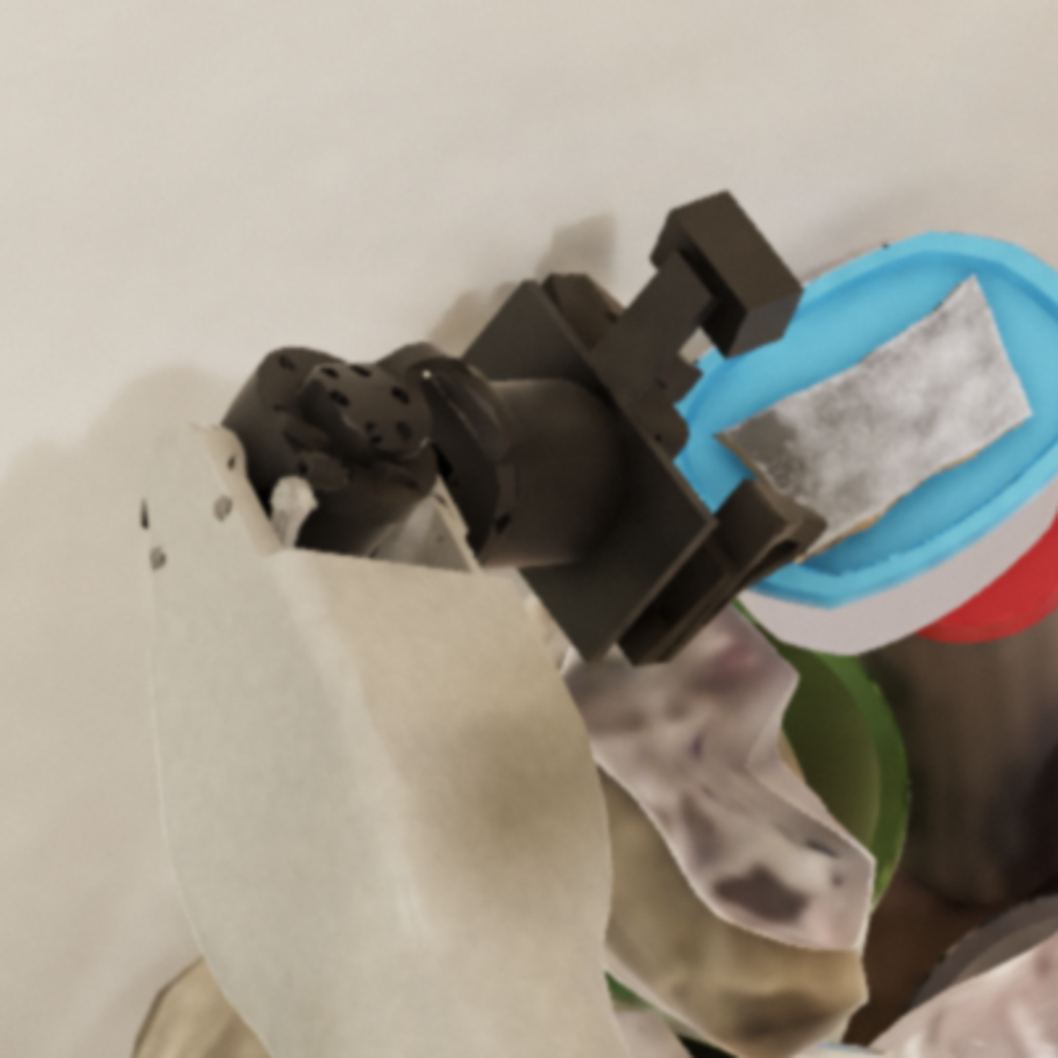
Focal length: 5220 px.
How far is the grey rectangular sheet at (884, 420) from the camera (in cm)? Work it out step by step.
Actual size ≈ 4.7 cm
Endpoints: (852, 368), (922, 481)
Size in the image = √((922 - 852)² + (481 - 368)²) = 133 px
Depth = focal length · actual size / size in the image = 5220 · 4.7 / 133 = 184.5 cm
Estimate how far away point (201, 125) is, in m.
1.51
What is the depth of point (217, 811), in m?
1.45
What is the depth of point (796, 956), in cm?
171.8
